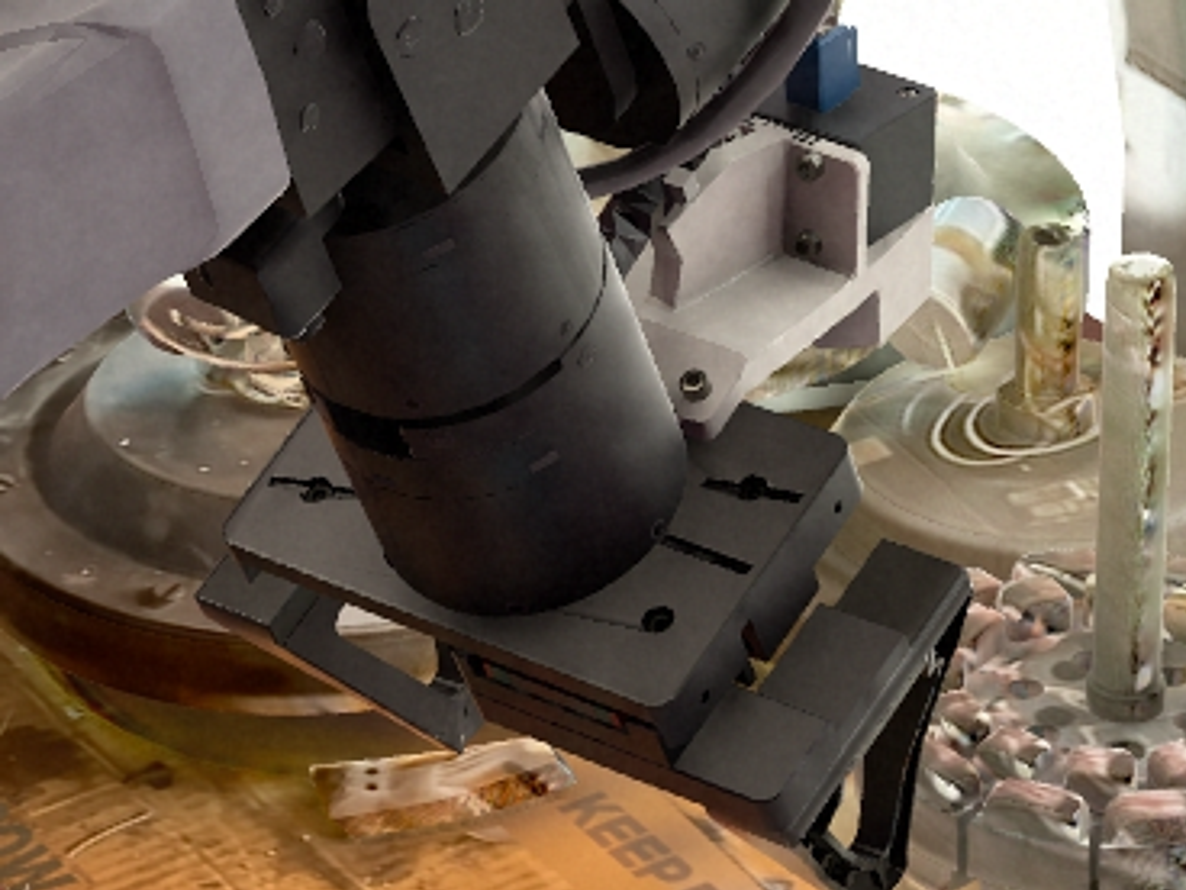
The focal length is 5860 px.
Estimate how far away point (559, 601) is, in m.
1.023
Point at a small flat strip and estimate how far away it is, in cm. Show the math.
Location: (488, 781)
Edges: (323, 803), (573, 771)
Apparent span = sqrt((573 - 323)^2 + (803 - 771)^2) = 252 px
Physical span ≈ 7.0 cm
Depth = focal length * physical span / apparent span = 5860 * 7.0 / 252 = 162.8 cm
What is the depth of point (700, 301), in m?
1.063
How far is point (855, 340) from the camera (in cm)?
109.4
